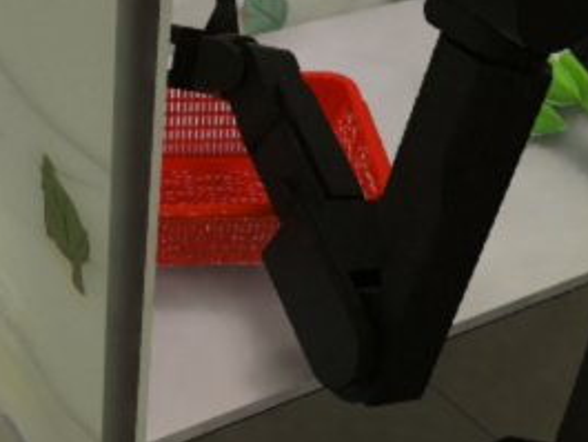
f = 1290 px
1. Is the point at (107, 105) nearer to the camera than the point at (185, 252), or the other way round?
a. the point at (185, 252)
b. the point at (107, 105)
b
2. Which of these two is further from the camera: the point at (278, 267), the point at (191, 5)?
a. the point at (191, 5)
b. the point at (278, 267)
a
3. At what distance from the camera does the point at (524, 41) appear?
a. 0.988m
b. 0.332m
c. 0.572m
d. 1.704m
a
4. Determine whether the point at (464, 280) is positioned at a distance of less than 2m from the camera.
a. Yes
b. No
a
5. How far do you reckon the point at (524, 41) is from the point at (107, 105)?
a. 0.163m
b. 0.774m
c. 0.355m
c
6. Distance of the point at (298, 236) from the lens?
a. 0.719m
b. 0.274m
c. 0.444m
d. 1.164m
d
